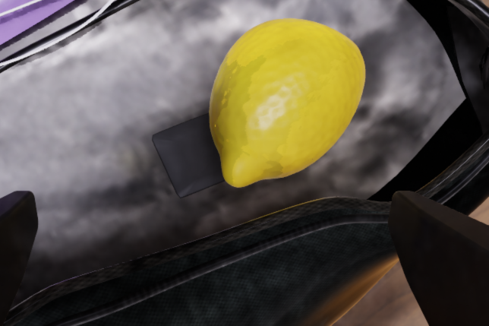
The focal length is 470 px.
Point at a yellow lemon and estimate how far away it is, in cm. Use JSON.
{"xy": [265, 100], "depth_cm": 17.7}
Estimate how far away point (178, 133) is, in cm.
22.8
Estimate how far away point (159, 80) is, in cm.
23.2
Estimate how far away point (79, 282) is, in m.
0.155
